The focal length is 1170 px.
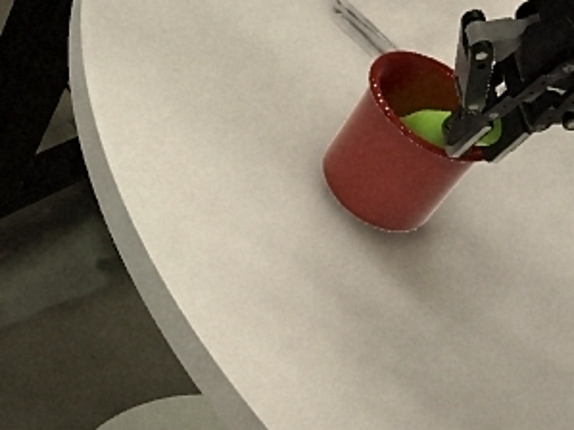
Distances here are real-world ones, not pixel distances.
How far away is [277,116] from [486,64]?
212 mm

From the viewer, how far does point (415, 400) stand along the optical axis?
2.123 ft

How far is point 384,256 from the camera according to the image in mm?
717

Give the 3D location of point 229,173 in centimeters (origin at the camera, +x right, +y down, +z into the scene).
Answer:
(-3.5, -2.5, 70.3)

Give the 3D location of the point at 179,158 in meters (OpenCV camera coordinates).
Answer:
(-0.064, -0.034, 0.692)

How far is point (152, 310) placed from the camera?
633 millimetres

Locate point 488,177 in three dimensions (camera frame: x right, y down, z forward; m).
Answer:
(0.144, -0.027, 0.826)

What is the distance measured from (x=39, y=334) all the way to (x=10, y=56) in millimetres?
399

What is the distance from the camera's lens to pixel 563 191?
858 mm

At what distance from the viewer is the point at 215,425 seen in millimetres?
1512

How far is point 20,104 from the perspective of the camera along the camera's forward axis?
51.56 inches

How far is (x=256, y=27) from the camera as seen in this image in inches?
32.20

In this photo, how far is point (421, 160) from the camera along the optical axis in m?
0.682

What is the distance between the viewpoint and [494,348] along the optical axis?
0.706 metres
